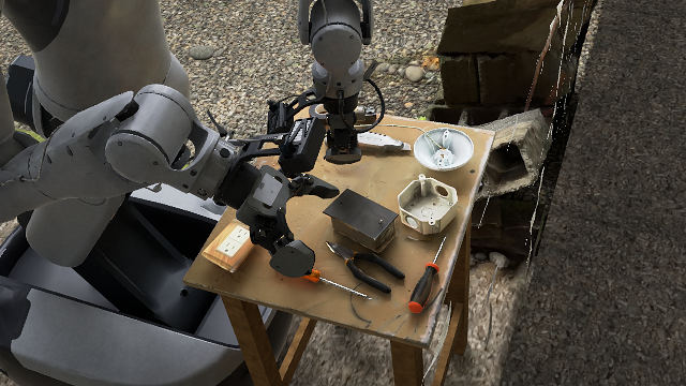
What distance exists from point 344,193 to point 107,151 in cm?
50.4

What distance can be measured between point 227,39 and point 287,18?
270 mm

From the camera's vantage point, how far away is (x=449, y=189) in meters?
1.258

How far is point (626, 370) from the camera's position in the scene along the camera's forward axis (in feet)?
5.915

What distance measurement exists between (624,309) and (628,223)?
0.302 metres

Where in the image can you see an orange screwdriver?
(314,275)

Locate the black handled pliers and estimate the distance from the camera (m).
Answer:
(346,257), 1.208 m

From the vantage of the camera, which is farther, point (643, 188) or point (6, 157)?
point (643, 188)

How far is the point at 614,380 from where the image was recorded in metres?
1.789

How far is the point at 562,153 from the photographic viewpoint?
2.400 meters

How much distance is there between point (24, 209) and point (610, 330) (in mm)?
1455

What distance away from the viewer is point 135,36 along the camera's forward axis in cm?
113.8

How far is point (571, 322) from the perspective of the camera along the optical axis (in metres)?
1.912

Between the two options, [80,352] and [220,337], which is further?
[220,337]

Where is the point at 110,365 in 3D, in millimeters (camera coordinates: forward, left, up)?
(1539, 483, -358)

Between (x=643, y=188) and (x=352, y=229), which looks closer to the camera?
(x=352, y=229)

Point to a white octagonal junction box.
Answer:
(417, 205)

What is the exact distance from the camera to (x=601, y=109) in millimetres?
2458

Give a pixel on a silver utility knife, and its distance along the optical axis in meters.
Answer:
(366, 138), 1.390 meters

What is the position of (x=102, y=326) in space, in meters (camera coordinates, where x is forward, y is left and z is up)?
(1.583, 0.515, -0.286)

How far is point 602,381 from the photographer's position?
5.872 ft
